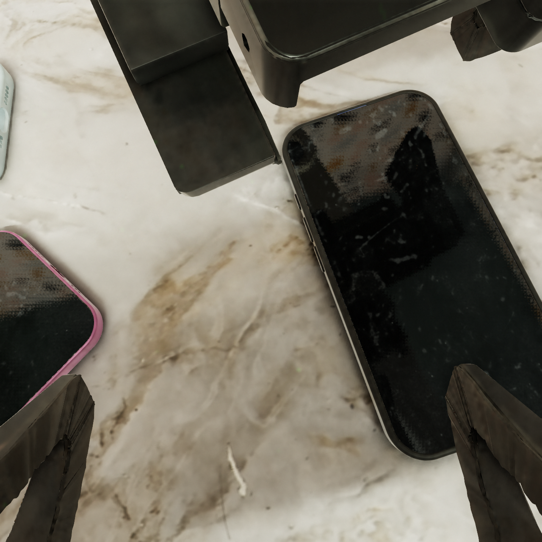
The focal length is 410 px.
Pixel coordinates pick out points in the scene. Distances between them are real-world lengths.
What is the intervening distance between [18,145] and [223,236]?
0.117 meters

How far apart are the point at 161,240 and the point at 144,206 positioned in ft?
0.064

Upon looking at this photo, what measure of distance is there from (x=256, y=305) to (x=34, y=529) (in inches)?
4.23

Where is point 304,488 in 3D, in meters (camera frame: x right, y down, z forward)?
(0.013, 0.083, 0.156)

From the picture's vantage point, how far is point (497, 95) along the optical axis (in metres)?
0.201

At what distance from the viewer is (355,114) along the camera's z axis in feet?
0.616

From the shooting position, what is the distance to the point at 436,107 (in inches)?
7.28

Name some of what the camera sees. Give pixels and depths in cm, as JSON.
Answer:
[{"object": "black phone case", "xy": [301, 197], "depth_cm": 17.9}]

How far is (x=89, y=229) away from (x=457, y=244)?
0.163 m

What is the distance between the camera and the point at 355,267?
0.169 meters

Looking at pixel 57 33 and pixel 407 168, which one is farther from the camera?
pixel 57 33

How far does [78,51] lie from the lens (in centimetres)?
22.1

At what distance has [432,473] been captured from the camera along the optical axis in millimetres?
155

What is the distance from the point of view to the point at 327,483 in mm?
156

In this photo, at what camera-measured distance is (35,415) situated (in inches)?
3.39

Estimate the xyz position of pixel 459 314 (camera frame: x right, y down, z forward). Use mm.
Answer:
(74, 17, 160)

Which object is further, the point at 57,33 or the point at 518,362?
the point at 57,33

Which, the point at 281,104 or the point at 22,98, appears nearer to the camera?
the point at 281,104
